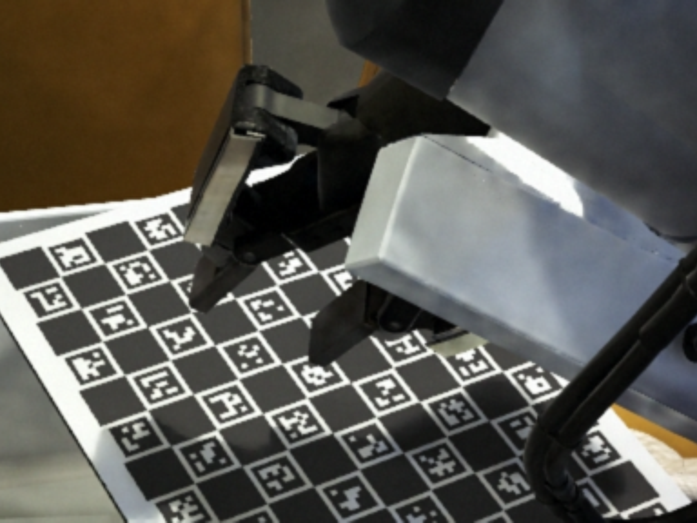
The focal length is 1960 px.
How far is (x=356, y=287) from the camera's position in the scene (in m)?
0.69

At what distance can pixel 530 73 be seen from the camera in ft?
1.31

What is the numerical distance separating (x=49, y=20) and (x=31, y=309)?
6.34 inches

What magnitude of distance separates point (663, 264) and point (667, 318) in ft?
0.40

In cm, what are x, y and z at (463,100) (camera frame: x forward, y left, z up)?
(41.9, -2.5, 3.4)

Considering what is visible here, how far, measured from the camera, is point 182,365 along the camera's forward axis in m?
0.77

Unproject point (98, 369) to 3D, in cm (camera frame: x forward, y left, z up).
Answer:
(76.5, 9.8, -4.2)

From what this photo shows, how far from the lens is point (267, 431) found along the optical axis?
0.75 meters

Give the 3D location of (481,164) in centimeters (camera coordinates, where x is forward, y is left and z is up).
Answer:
(51.8, -3.5, 2.6)

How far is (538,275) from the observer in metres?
0.52

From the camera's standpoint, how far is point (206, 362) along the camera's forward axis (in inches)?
30.51

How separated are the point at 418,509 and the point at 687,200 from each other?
0.33 meters

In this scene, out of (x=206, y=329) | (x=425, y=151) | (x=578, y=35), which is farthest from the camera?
(x=206, y=329)

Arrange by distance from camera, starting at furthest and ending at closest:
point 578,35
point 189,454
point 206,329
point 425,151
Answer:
point 206,329 → point 189,454 → point 425,151 → point 578,35

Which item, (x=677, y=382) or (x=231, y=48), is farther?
(x=231, y=48)

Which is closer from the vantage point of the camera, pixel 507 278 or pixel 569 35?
pixel 569 35

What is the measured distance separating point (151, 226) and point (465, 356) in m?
0.14

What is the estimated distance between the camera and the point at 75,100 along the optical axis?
0.91m

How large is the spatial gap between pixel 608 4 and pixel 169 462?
15.49 inches

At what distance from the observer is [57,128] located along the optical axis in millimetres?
920

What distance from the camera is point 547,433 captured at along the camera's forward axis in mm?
471

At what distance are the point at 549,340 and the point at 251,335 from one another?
11.19 inches

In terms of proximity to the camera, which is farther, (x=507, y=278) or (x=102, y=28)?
(x=102, y=28)
